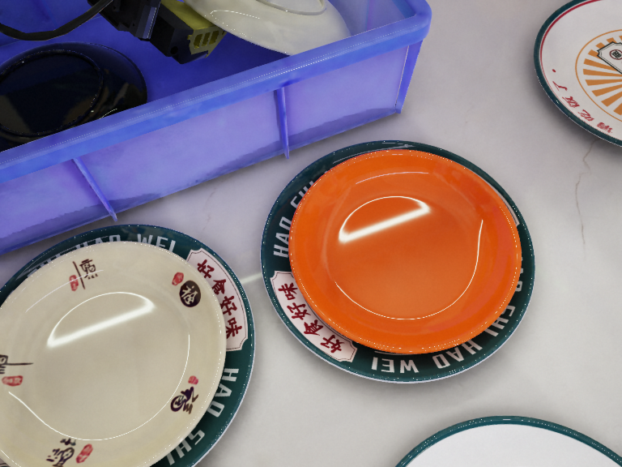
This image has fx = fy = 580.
Measured across, the orange plate located at 442,265 comes to 5.9 inches.
